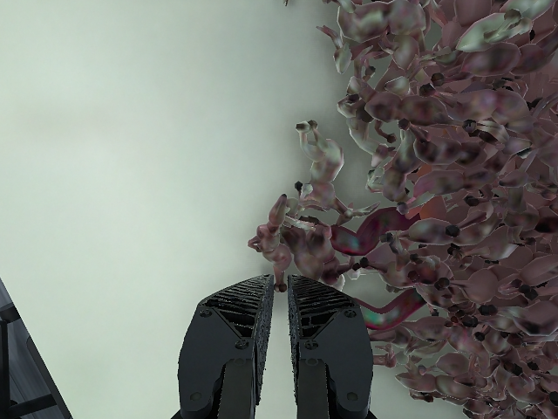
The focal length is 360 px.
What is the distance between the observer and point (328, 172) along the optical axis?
16.4 centimetres

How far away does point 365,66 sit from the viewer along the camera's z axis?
159 mm

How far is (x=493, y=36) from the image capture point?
0.120 meters

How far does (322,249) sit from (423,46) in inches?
3.85

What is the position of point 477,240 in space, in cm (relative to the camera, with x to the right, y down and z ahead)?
(8.7, 1.4, 15.5)

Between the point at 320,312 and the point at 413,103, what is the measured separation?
0.090 meters

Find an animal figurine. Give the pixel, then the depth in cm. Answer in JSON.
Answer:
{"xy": [266, 237], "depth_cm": 16.2}

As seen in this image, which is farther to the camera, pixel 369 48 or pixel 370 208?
pixel 370 208

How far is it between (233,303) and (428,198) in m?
0.094

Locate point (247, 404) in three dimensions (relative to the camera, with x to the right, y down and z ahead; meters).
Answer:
(-0.008, 0.051, 0.094)

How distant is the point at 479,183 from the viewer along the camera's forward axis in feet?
0.483

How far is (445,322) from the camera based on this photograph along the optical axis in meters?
0.181

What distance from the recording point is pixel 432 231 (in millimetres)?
154

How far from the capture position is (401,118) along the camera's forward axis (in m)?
0.144

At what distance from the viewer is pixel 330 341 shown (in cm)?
11.9

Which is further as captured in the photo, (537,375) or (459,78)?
(537,375)

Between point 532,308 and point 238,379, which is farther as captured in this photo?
point 532,308

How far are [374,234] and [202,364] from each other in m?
0.100
